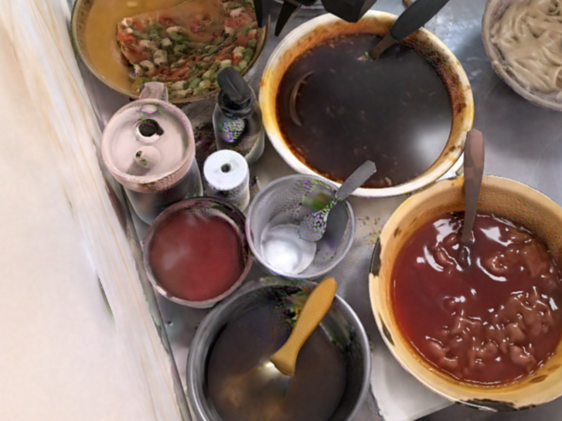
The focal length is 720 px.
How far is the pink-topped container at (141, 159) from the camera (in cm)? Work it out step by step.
Actual span: about 8.1 cm
Edge pixels: (114, 177), (191, 127)
Span in pixels = sqrt((191 - 114)^2 + (177 - 127)^2) = 92 px
Depth = focal length * actual span / span in pixels = 720 * 8.1 / 92 = 63.4 cm
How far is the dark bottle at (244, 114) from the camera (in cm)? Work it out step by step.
Actual span: about 5.0 cm
Edge pixels: (212, 117), (262, 113)
Span in pixels = sqrt((262 - 212)^2 + (117 - 113)^2) = 50 px
Depth = focal length * actual span / span in pixels = 720 * 5.0 / 50 = 72.0 cm
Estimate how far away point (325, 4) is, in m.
0.681
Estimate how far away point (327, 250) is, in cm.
76.1
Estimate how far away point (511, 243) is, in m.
0.758
